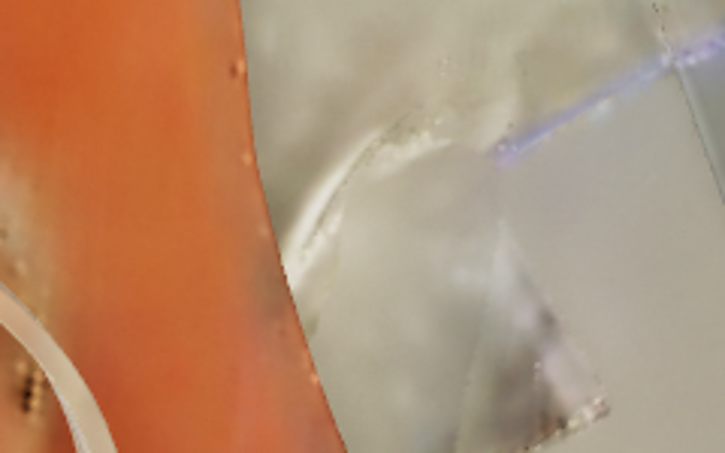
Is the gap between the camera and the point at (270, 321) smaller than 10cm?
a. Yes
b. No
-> b
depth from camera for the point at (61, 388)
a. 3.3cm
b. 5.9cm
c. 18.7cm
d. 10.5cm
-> c
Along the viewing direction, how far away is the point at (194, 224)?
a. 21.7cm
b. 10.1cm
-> a
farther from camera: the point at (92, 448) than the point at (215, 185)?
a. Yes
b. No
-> b
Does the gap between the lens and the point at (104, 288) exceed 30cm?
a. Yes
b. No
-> b
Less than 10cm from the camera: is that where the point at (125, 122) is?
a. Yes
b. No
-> b
